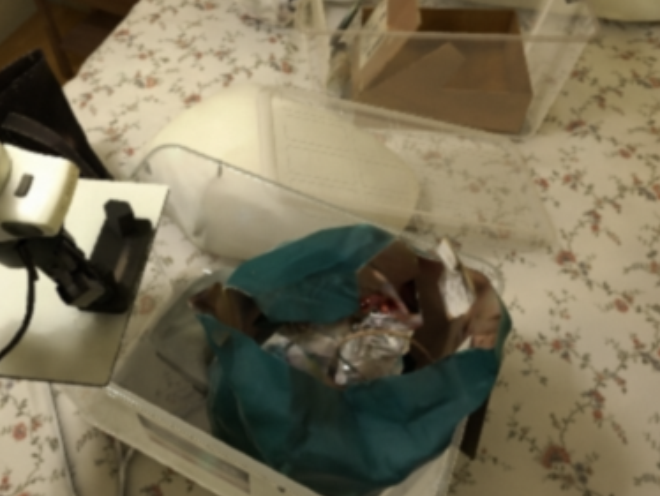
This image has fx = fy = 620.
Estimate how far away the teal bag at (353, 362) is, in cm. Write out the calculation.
Physical size ≈ 29.0 cm
Opposite edges: (270, 250), (428, 462)
Size in the image = √((428 − 270)² + (462 − 250)²) = 264 px
Distance = focal length × physical size / size in the image = 620 × 29.0 / 264 = 68.1 cm
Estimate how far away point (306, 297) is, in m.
0.710
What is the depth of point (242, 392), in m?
0.623
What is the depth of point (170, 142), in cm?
114.2
